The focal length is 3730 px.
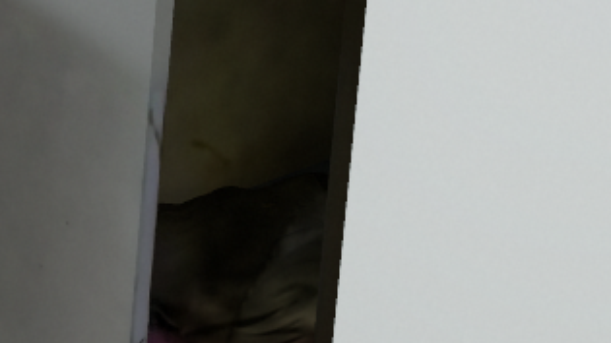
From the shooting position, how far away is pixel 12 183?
316.3cm

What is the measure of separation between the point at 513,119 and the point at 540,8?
49 mm

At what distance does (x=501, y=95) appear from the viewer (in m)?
1.45

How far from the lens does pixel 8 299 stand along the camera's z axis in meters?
3.21

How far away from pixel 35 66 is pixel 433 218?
1.63 m

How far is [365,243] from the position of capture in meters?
1.52

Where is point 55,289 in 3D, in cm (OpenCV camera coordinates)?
(-21.2, 10.0, 315.8)

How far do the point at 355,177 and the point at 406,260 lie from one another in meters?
0.04

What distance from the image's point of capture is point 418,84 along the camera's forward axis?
148.3cm

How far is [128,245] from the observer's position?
3.07 meters

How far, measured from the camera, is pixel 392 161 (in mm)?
1502

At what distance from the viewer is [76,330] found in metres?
3.15

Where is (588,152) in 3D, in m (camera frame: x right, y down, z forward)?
(0.108, -0.007, 1.431)

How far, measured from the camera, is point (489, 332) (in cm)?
148.9

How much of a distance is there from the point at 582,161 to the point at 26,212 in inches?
69.26

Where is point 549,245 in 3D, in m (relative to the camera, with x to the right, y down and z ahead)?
(0.095, 0.029, 1.456)
